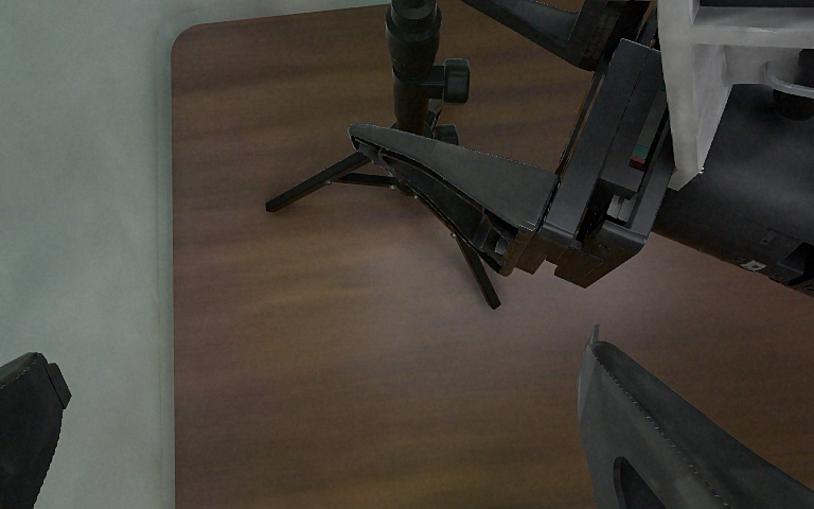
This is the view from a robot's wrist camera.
Moving straight along its axis, the tool tip reaches the level of the spot at (452, 434) after 149 mm.
The TCP must translate sideways to align with the spot at (590, 137), by 68 mm right.
To line the gripper up with the spot at (452, 434), it needs to move 43 mm right.
The forward distance from the fingertips along the approach axis to the spot at (590, 137) is 81 mm.
